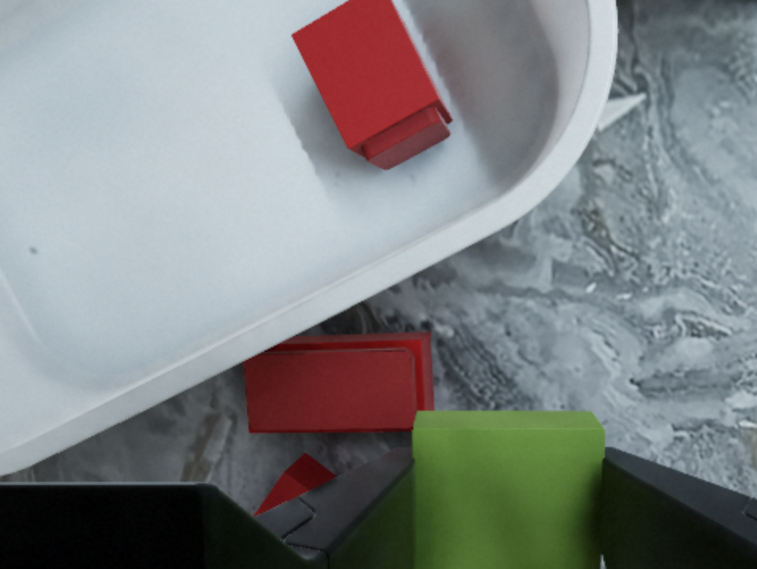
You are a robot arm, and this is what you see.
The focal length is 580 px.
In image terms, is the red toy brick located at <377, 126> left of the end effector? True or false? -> True.
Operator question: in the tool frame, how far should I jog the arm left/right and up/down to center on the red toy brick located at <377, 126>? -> Left 1.2 in / up 3.0 in.
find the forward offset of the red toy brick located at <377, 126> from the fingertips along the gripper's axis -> Approx. 3.1 in.
